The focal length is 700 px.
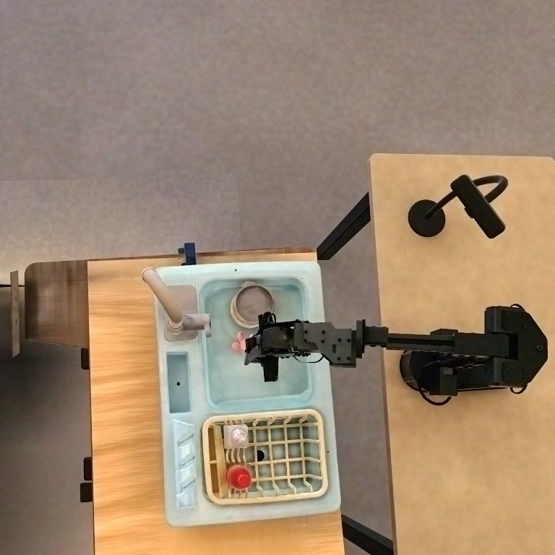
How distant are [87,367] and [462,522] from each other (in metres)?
0.981

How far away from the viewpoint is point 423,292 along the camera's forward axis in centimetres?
128.4

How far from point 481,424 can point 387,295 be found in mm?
284

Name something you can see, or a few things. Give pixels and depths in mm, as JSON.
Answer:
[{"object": "gray faucet spout", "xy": [178, 313], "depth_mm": 943}, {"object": "red bottle", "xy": [241, 477], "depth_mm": 984}, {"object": "yellow dish rack", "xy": [216, 449], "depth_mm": 1056}]

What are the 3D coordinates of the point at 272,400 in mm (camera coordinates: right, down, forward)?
(-8, 198, 1125)

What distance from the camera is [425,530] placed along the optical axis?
3.940 feet

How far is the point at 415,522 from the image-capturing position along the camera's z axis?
1.201m

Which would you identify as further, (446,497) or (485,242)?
(485,242)

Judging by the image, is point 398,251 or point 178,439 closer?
point 178,439

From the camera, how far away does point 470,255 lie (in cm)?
131.4

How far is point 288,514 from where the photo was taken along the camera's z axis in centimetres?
106.1

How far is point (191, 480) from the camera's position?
1.043 meters

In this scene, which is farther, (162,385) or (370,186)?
(370,186)

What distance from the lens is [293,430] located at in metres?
1.140

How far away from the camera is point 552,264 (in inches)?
52.65

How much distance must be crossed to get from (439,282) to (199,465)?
0.552m

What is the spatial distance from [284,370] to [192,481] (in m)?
0.233

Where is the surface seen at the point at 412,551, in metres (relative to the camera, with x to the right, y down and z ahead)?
(0.229, 0.465, 1.190)
